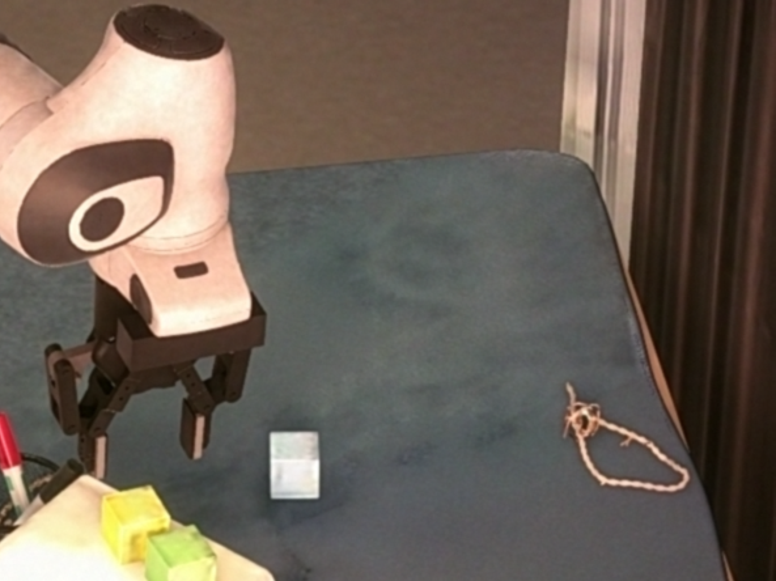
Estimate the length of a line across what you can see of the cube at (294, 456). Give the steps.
Real span ≈ 4.8 cm
Opposite edges: (294, 431), (294, 498)
Apparent span = 498 - 431 = 67 px
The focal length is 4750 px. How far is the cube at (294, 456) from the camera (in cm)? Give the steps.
Distance = focal length × real span / apparent span = 4750 × 4.8 / 67 = 340.3 cm
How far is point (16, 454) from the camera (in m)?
3.30
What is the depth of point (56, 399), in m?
3.05
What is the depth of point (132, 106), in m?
2.88
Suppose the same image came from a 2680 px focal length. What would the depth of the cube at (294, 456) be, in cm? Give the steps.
Distance = focal length × real span / apparent span = 2680 × 4.8 / 67 = 192.0 cm
